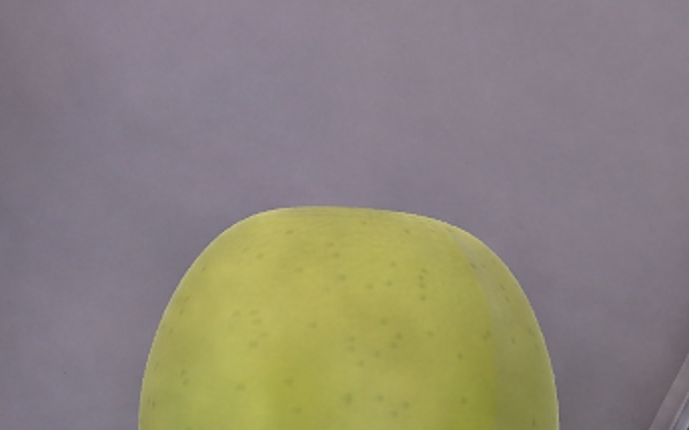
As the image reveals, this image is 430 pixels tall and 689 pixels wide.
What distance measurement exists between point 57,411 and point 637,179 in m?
0.125

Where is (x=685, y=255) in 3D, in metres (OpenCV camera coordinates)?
(0.068, 0.008, 0.624)

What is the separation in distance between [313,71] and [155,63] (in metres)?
0.033

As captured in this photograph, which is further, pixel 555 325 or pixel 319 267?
pixel 555 325

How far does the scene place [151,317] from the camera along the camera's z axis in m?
0.624

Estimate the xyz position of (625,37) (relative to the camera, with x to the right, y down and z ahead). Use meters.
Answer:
(0.058, -0.037, 0.645)

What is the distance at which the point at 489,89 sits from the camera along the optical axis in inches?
25.27

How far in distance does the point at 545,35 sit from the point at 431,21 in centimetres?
2.4

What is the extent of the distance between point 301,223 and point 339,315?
0.079ft

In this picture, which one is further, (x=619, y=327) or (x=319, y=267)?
(x=619, y=327)

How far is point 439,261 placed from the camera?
1.804 ft

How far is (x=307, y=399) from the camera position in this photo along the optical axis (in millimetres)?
536

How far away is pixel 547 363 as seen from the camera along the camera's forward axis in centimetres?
56.3

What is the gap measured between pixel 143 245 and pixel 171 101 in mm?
33

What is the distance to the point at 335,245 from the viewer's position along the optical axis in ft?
1.801

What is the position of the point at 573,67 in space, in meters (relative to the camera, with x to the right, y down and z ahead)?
(0.047, -0.030, 0.643)

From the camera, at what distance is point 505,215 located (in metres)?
0.630

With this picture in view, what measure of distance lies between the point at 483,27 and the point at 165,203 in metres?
0.076

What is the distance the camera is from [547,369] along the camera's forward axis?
0.561 m

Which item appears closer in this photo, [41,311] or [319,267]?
[319,267]

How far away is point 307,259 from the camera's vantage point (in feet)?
1.796
